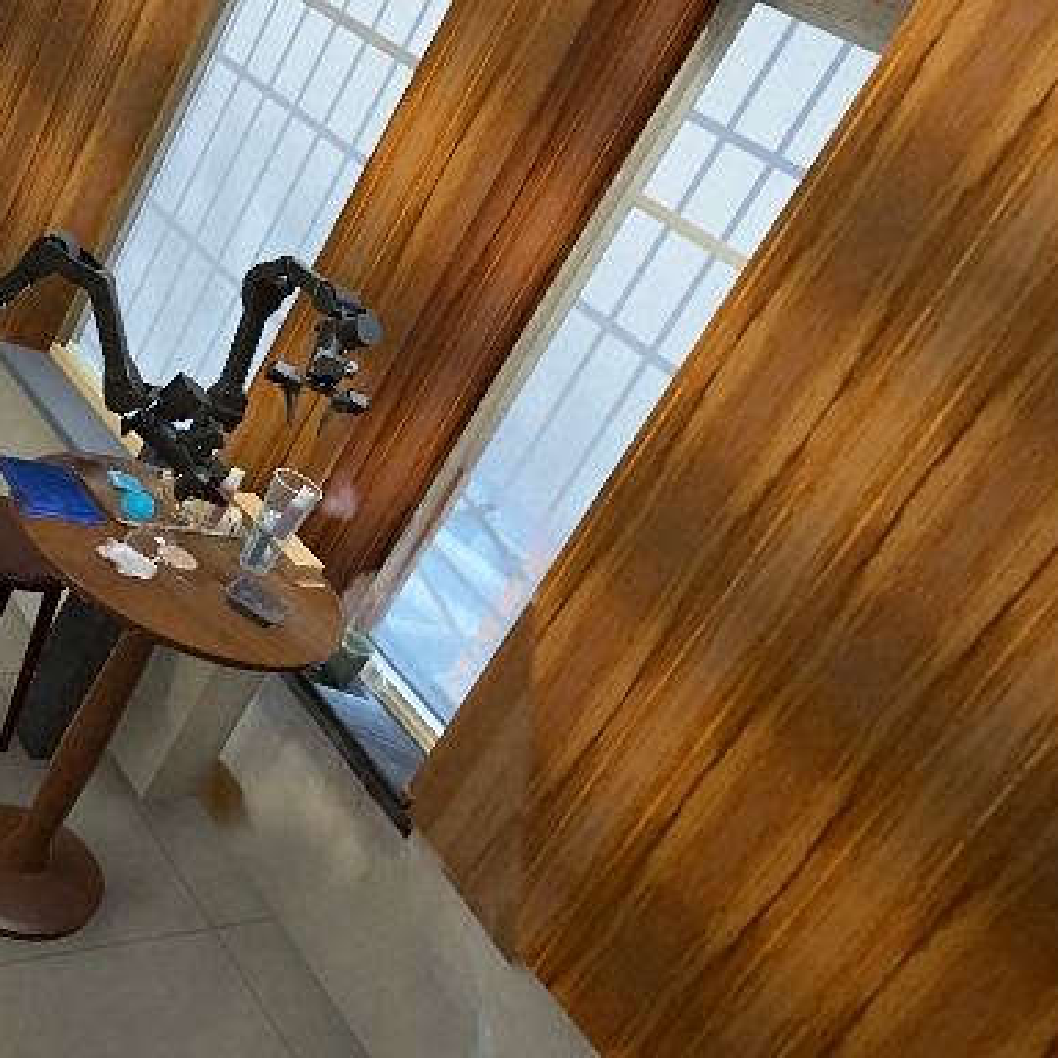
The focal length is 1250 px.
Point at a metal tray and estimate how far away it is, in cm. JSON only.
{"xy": [92, 480], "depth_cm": 217.8}
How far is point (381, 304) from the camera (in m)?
2.438
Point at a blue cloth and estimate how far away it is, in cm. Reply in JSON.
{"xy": [64, 502], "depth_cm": 203.2}
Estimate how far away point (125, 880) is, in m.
2.528
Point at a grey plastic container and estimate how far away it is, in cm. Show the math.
Location: (249, 604)
Endpoints: (229, 584), (282, 619)
Apparent size = sqrt((282 - 229)^2 + (619 - 584)^2) = 64 px
Actual size: about 11.0 cm
Depth = focal length * actual size / apparent size = 1250 * 11.0 / 64 = 214.8 cm
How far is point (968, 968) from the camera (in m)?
1.748
